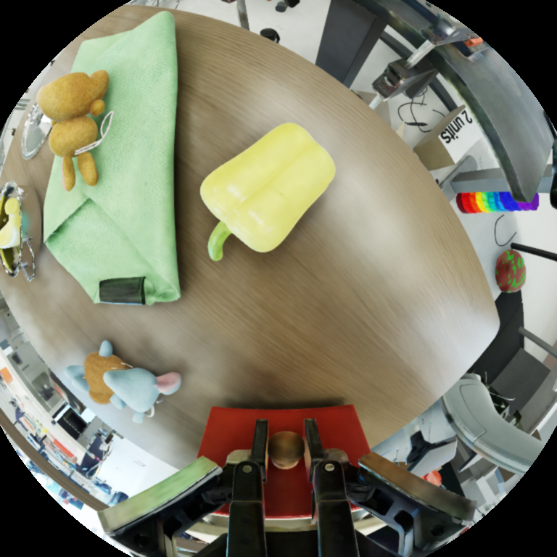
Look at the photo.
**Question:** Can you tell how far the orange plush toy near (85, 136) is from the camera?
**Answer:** Close to 7.5 centimetres.

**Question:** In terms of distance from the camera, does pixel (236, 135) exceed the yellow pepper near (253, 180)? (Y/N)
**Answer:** Y.

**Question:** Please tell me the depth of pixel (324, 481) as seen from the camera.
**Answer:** About 6.0 centimetres from the camera.

